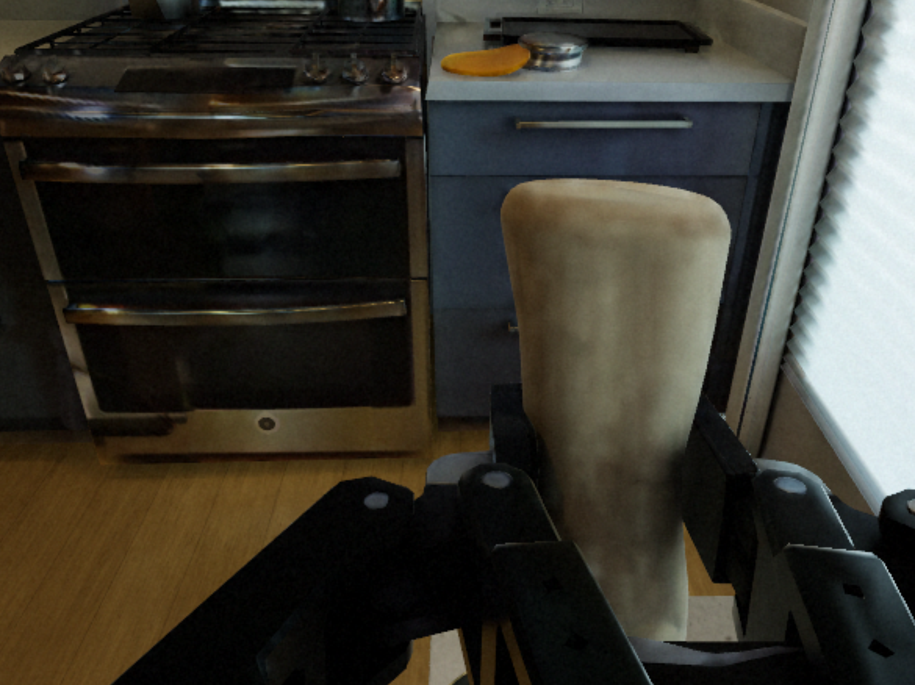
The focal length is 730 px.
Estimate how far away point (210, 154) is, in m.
1.329
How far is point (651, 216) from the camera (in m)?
0.119
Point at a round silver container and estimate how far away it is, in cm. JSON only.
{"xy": [570, 52], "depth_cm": 143.9}
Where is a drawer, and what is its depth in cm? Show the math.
Location: (592, 147)
Edge pixels: (430, 137), (753, 137)
Apparent span = 753 - 430 = 323 px
Real span ≈ 63.7 cm
Distance from the camera = focal length · real span / apparent span = 730 · 63.7 / 323 = 144.0 cm
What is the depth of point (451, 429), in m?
1.838
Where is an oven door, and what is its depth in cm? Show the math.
Location: (233, 352)
Edge pixels: (73, 372), (429, 366)
Apparent span = √((429 - 73)² + (372 - 366)²) = 356 px
Real span ≈ 74.0 cm
Distance from the camera = focal length · real span / apparent span = 730 · 74.0 / 356 = 151.7 cm
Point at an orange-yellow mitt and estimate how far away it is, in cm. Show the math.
Location: (495, 63)
Edge pixels: (442, 70), (529, 56)
Apparent span = √((529 - 442)² + (70 - 56)²) = 88 px
Real span ≈ 17.1 cm
Distance from the camera = focal length · real span / apparent span = 730 · 17.1 / 88 = 141.9 cm
